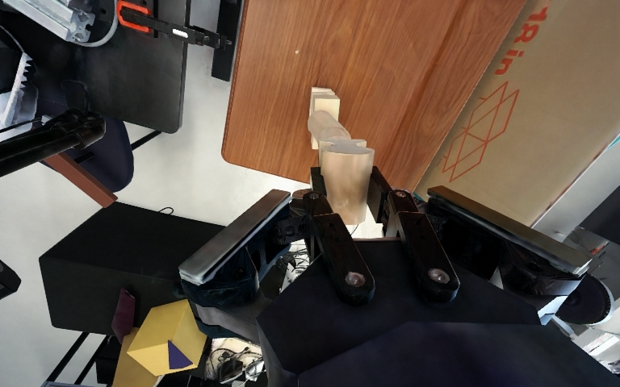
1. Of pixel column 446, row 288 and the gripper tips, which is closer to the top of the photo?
the gripper tips
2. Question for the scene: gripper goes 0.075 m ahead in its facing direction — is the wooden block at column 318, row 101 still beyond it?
yes
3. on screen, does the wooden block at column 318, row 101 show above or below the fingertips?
above
